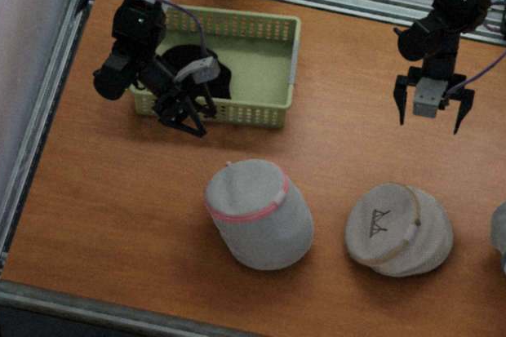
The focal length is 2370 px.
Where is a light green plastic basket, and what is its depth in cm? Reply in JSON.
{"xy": [272, 86], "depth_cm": 441.7}
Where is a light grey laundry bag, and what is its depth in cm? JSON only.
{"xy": [264, 231], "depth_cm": 412.2}
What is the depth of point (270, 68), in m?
4.44
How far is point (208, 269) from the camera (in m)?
4.20
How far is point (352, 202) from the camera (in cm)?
428.7
